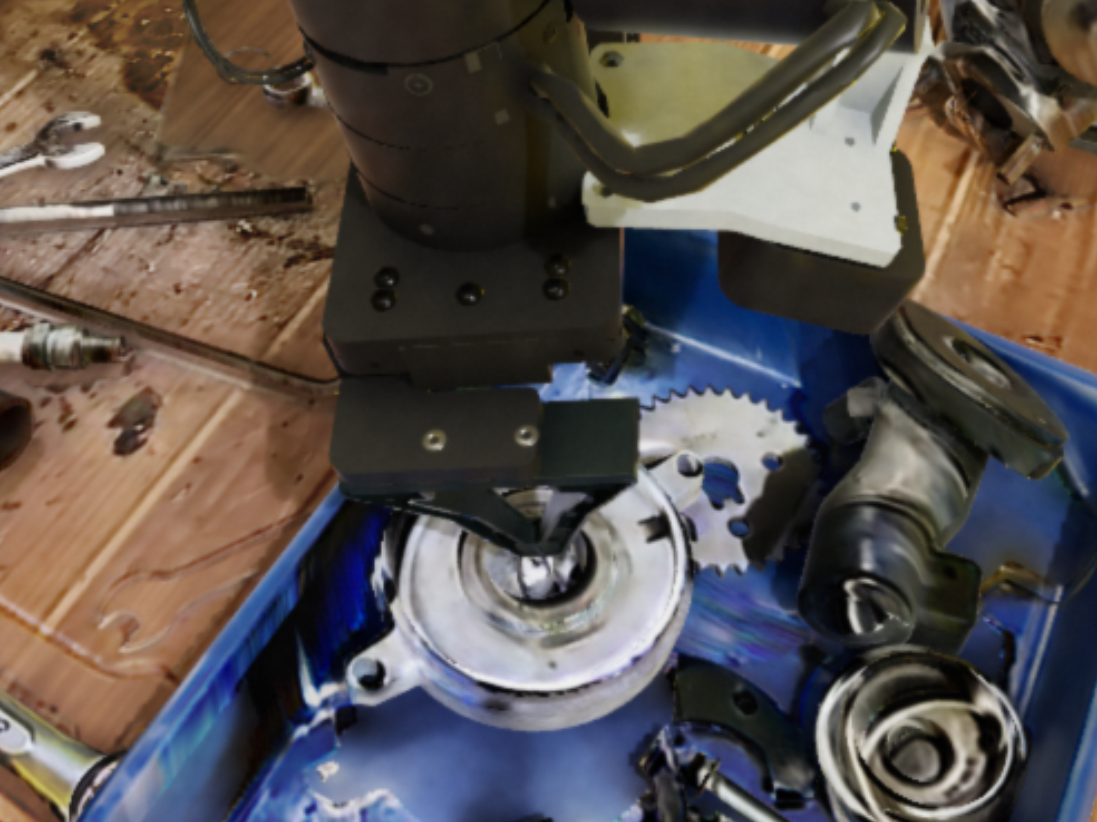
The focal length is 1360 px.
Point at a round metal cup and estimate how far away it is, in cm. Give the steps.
Pixel: (915, 767)
Edge pixels: (816, 714), (1018, 779)
Apparent size = sqrt((1018 - 816)^2 + (779 - 714)^2) = 212 px
Physical size ≈ 5.6 cm
Distance from the camera = focal length * physical size / apparent size = 1360 * 5.6 / 212 = 35.9 cm
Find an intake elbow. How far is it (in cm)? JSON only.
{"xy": [899, 564], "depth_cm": 38.6}
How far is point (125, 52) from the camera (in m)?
0.577
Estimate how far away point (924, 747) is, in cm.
38.1
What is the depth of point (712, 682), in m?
0.392
